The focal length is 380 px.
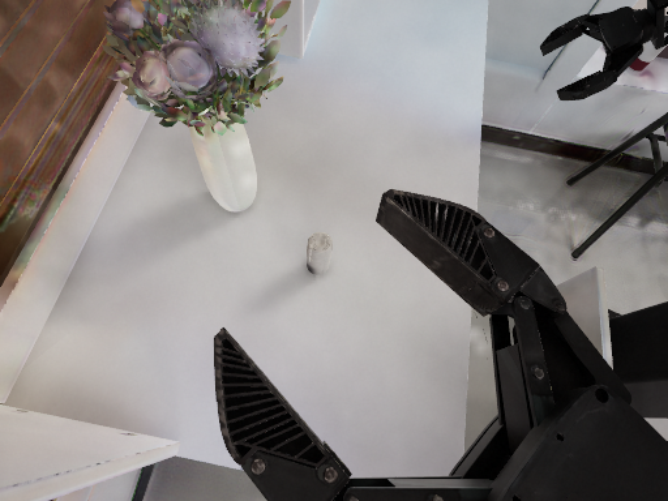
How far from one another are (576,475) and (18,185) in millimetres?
684

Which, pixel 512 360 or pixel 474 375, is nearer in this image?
pixel 512 360

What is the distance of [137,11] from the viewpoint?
0.374 metres

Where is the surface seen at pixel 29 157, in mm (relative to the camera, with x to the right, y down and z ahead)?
(-437, -134, 551)

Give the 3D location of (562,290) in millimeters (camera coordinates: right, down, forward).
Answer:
(435, 76, 729)

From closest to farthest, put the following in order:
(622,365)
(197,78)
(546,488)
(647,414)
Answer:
1. (546,488)
2. (197,78)
3. (622,365)
4. (647,414)

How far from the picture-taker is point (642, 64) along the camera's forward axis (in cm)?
133.5

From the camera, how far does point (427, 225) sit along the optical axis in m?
0.171

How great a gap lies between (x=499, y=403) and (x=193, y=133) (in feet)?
1.397

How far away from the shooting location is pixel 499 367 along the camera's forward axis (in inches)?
6.55

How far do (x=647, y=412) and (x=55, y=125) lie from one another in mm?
1190

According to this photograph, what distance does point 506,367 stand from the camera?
15.9 cm

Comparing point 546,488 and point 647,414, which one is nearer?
point 546,488

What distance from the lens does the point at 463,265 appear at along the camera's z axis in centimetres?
16.2

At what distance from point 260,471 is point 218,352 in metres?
0.043

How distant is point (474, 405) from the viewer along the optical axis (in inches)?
28.71

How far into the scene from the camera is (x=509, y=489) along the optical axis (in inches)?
4.61

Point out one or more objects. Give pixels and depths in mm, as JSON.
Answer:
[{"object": "small white cylinder", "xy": [315, 262], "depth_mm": 534}]
